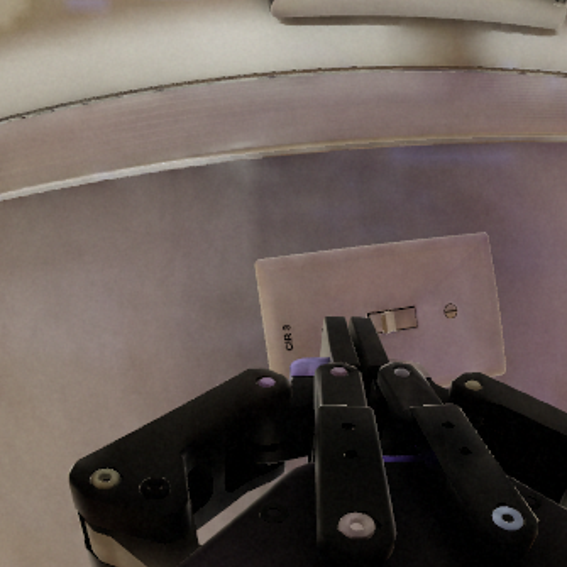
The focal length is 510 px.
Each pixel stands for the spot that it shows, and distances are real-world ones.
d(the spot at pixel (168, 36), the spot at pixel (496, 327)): 0.219 m
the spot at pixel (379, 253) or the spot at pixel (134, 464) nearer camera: the spot at pixel (134, 464)
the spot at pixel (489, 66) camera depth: 0.253 m
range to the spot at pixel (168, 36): 0.234 m
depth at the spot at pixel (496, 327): 0.231 m
